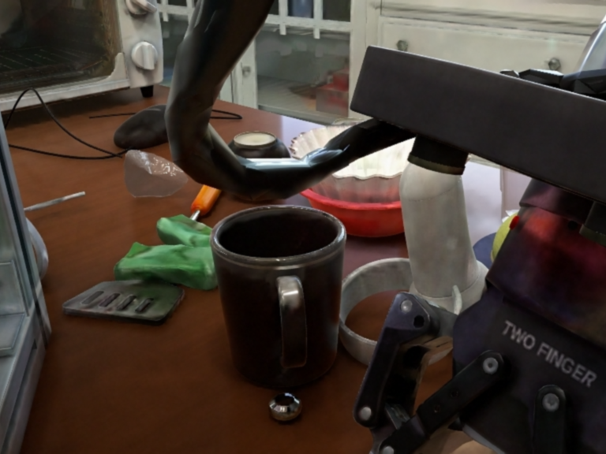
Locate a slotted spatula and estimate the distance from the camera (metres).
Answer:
(162, 291), 0.459 metres

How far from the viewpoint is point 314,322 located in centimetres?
35.1

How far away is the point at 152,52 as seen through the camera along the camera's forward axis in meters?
0.915

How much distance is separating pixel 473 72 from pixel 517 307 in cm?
10.1

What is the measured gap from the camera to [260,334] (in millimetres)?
350

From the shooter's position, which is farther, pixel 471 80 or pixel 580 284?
pixel 580 284

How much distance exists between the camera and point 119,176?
678mm

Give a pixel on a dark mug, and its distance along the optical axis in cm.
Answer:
(252, 249), 39.5 cm

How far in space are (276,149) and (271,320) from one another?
0.281m

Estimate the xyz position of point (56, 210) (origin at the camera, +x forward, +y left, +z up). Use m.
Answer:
(0.603, 0.228, 0.015)

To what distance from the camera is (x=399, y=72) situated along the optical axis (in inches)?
7.41

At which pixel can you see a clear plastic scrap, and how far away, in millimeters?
[137,164], 589 millimeters

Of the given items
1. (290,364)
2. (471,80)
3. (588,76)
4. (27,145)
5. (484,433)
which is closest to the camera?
(471,80)

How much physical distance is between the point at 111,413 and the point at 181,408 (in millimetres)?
38

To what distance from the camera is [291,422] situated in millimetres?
345

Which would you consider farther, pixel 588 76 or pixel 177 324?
pixel 177 324

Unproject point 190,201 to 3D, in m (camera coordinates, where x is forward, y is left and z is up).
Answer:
(0.617, 0.108, 0.025)

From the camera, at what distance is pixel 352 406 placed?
1.162ft

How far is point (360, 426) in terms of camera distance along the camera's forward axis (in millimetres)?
340

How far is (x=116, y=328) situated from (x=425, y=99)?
0.313 metres

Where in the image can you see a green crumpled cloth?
(191, 272)
